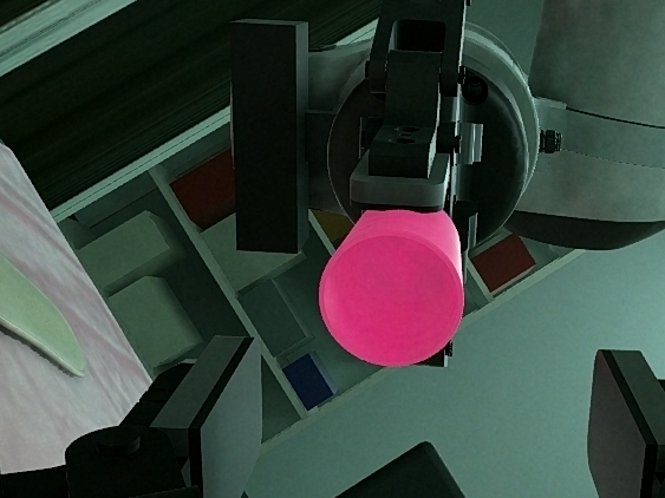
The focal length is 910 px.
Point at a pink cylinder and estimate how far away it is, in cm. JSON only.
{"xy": [371, 302], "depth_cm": 22.3}
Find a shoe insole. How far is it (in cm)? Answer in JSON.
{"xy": [43, 328], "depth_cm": 71.0}
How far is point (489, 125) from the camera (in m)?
0.328
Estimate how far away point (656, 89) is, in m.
0.419
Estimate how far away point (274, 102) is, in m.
0.351
